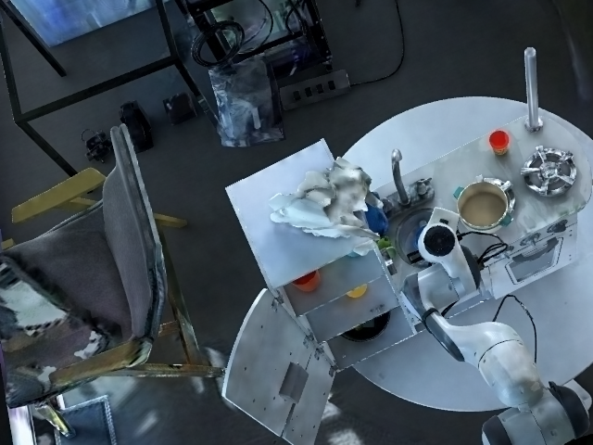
[request] Between pixel (312, 23) and the cream pot @ (478, 204), what's the distance?
[reply] 154 centimeters
[request] Tell me the distance from the viewpoint to the socket strip @ (333, 81).
[reply] 409 centimeters
[request] Report the depth value at the lounge chair @ (114, 289).
[reply] 360 centimeters
[request] The cloth @ (342, 189) — depth?
[reply] 219 centimeters
[request] From the camera's point of view, which is nearer: the cream pot @ (478, 204) or pixel (227, 69)?
[reply] the cream pot @ (478, 204)
[request] Nearer to camera: pixel (572, 228), or pixel (312, 23)?
[reply] pixel (572, 228)
